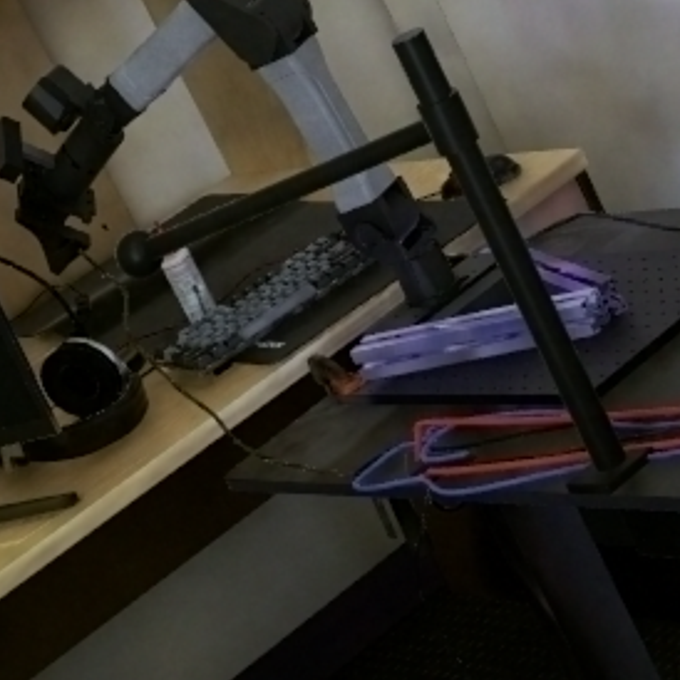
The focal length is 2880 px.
[request] The headphones at (100,395) nearer to the lens than point (160,187)? (yes/no)
[reply] Yes
[request] Can you tell how far point (60,636) is from the camera? Answer in a sentence.
[reply] Point (60,636) sits about 4.17 m away.
[request] Camera distance of point (465,318)? Tell me briefly.
[reply] Around 3.23 m.
[request] What distance separates point (408,256) from the camera? Answer in a sentence.
[reply] I'd estimate 3.31 m.
